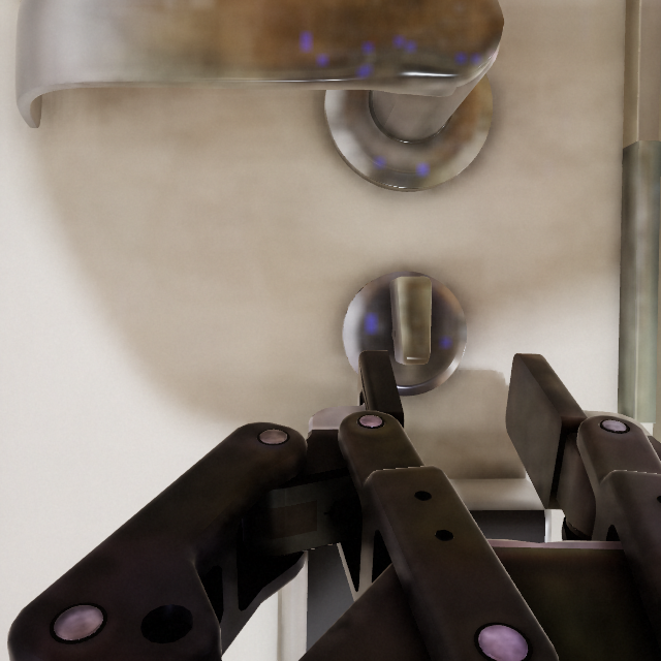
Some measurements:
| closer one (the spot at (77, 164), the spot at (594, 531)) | the spot at (594, 531) |
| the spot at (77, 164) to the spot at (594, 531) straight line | 17.4 centimetres |
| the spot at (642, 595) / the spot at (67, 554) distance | 17.3 centimetres |
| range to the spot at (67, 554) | 20.3 centimetres |
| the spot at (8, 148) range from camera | 20.1 centimetres |
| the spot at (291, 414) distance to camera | 20.7 centimetres |
